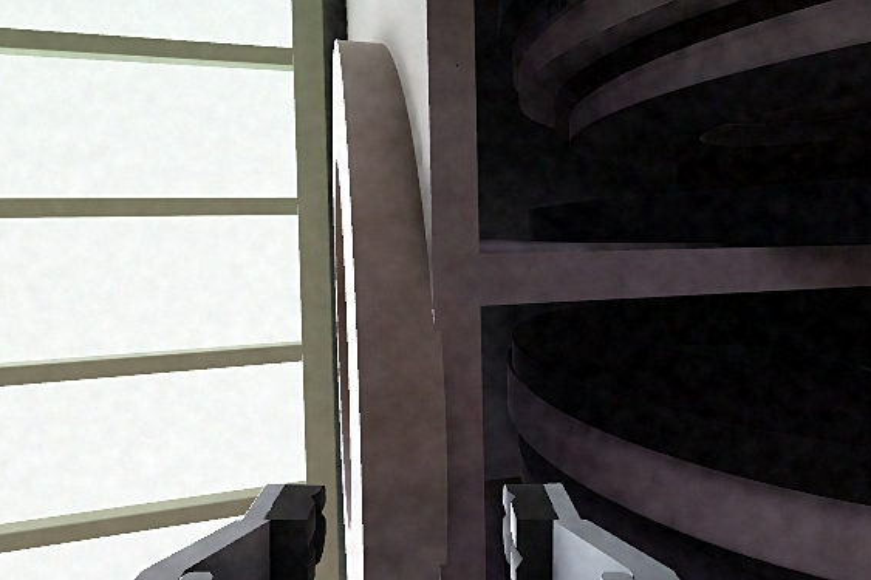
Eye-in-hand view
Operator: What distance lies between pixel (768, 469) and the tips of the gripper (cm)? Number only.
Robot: 17.7
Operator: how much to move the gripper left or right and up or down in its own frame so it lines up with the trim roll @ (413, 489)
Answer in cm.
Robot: left by 0.1, down by 1.1
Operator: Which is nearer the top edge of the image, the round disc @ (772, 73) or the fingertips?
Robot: the round disc @ (772, 73)
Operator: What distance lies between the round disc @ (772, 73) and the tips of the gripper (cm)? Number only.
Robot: 24.3
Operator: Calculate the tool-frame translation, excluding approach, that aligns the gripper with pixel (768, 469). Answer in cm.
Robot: right by 15.4, down by 3.2
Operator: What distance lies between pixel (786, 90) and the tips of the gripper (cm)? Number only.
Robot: 27.5
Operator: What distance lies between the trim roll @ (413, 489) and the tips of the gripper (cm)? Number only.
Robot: 2.9
